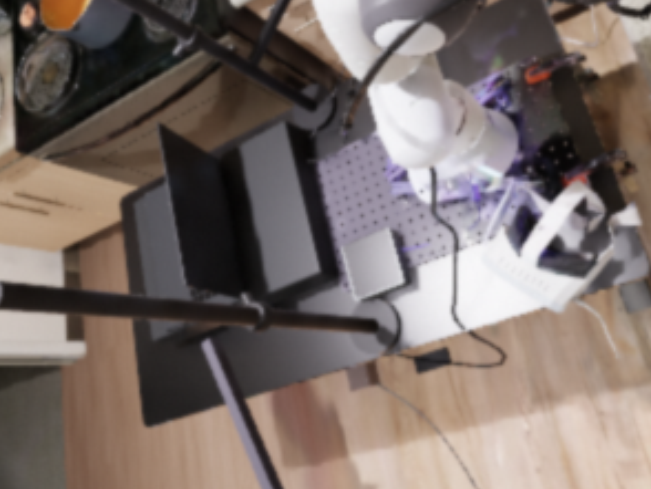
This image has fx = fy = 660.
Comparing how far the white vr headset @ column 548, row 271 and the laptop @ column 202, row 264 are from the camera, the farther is the laptop.
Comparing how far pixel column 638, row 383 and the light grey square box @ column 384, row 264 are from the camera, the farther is pixel column 638, row 383.
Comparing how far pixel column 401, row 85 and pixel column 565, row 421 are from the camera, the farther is pixel column 565, row 421.
